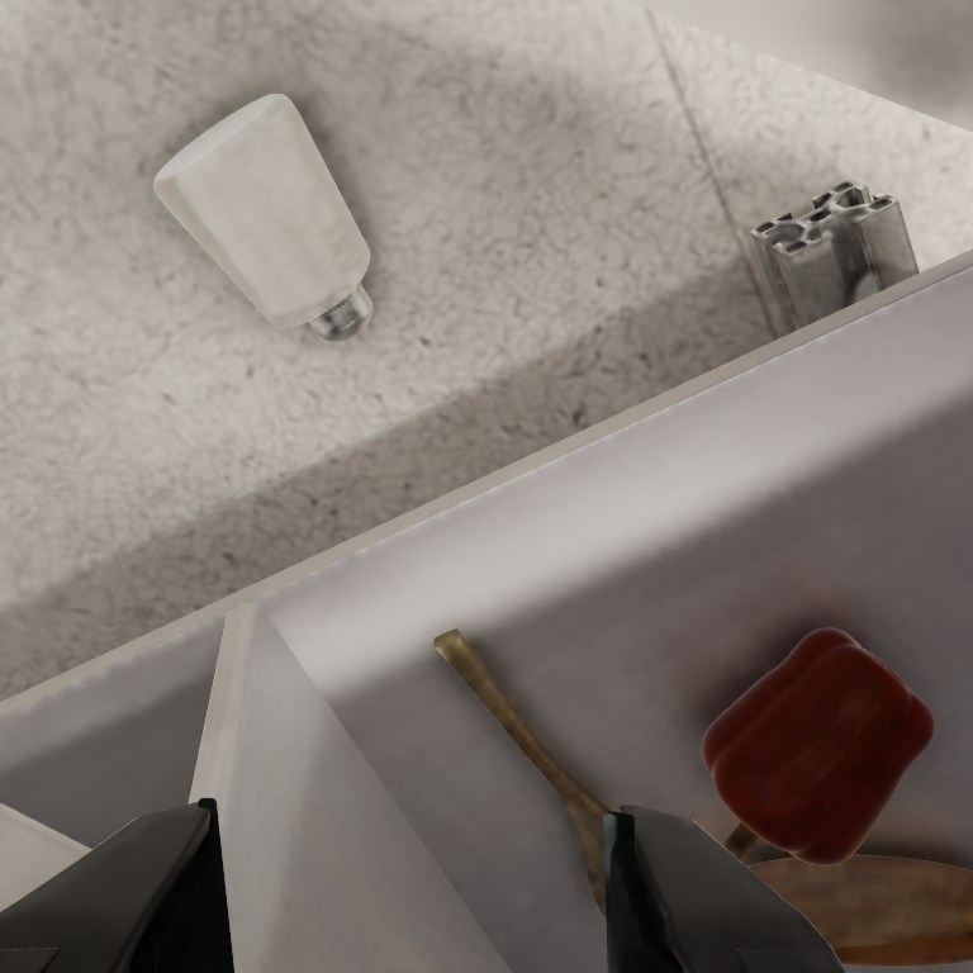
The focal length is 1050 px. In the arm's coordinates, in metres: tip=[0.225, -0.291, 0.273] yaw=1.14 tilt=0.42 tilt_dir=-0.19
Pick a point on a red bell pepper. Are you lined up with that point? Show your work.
Red bell pepper: at (787, 764)
Where the gripper would land: (383, 294)
Offset right in the picture ≈ 0.096 m
Offset up in the picture ≈ -0.080 m
Picture right, in the arm's axes = (cos(yaw), sin(yaw)) = (cos(1.14), sin(1.14)) = (0.418, 0.909)
Picture up, in the arm's axes = (-sin(yaw), cos(yaw)) = (-0.909, 0.418)
Move = offset right × picture right + offset up × picture up = 0.096 × (0.418, 0.909) + (-0.080) × (-0.909, 0.418) = (0.113, 0.054) m
Target = tip + move = (0.225, -0.291) + (0.113, 0.054) = (0.338, -0.237) m
Length of the move = √(0.113² + 0.054²) = 0.125 m
Lined up (within 0.02 m)? 0.125 ≥ 0.02, so no
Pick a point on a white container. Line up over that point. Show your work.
White container: at (251, 189)
Where the gripper would land: (383, 294)
Offset right in the picture ≈ -0.037 m
Offset up in the picture ≈ 0.046 m
Picture right, in the arm's axes = (cos(yaw), sin(yaw)) = (cos(1.14), sin(1.14)) = (0.418, 0.909)
Picture up, in the arm's axes = (-sin(yaw), cos(yaw)) = (-0.909, 0.418)
Move = offset right × picture right + offset up × picture up = -0.037 × (0.418, 0.909) + 0.046 × (-0.909, 0.418) = (-0.057, -0.014) m
Target = tip + move = (0.225, -0.291) + (-0.057, -0.014) = (0.168, -0.305) m
Length of the move = √((-0.057)² + (-0.014)²) = 0.059 m
Already lined up (within 0.02 m)? 0.059 ≥ 0.02, so no
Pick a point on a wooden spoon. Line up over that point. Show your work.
Wooden spoon: at (591, 826)
Where the gripper would land: (383, 294)
Offset right in the picture ≈ 0.055 m
Offset up in the picture ≈ -0.134 m
Picture right, in the arm's axes = (cos(yaw), sin(yaw)) = (cos(1.14), sin(1.14)) = (0.418, 0.909)
Picture up, in the arm's axes = (-sin(yaw), cos(yaw)) = (-0.909, 0.418)
Move = offset right × picture right + offset up × picture up = 0.055 × (0.418, 0.909) + (-0.134) × (-0.909, 0.418) = (0.145, -0.006) m
Target = tip + move = (0.225, -0.291) + (0.145, -0.006) = (0.370, -0.297) m
Length of the move = √(0.145² + (-0.006)²) = 0.145 m
Already lined up (within 0.02 m)? 0.145 ≥ 0.02, so no
